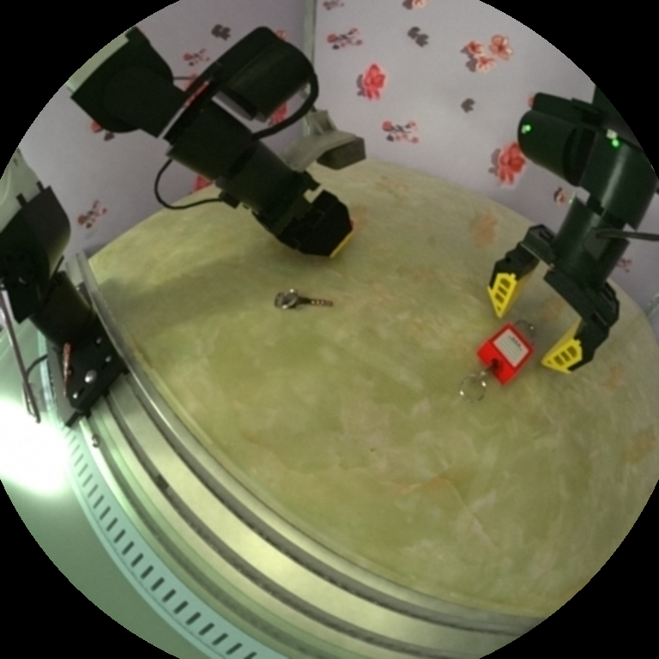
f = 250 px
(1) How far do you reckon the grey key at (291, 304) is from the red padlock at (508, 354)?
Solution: 18.8 centimetres
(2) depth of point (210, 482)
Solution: 13.3 centimetres
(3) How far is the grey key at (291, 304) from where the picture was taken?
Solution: 20.6 centimetres
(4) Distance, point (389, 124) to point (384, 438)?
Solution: 74.1 centimetres
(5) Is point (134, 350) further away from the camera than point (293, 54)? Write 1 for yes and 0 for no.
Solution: 1
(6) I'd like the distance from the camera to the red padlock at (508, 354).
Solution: 16.8 centimetres
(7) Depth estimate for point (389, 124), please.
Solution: 51.1 centimetres
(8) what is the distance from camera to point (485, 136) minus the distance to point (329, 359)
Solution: 20.4 centimetres
